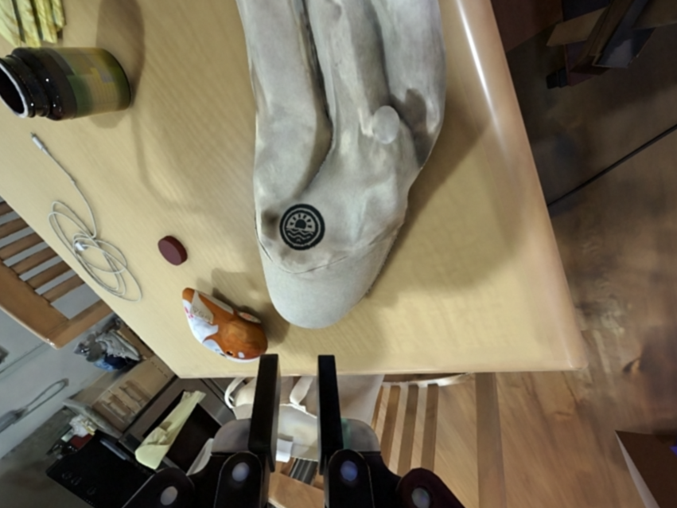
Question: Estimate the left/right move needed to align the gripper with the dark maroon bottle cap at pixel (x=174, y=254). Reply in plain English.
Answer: For the dark maroon bottle cap at pixel (x=174, y=254): 6.6 inches to the left.

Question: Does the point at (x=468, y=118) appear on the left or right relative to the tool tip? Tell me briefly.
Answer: Should be right.

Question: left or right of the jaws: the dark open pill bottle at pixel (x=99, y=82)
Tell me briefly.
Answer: My answer: left.

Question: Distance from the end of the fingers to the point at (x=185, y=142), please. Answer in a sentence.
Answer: The fingertips are 10.0 inches from the point at (x=185, y=142).

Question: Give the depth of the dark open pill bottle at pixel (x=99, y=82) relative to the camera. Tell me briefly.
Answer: Roughly 9.2 inches from the viewpoint.

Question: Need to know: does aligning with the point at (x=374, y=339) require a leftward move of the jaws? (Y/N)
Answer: N

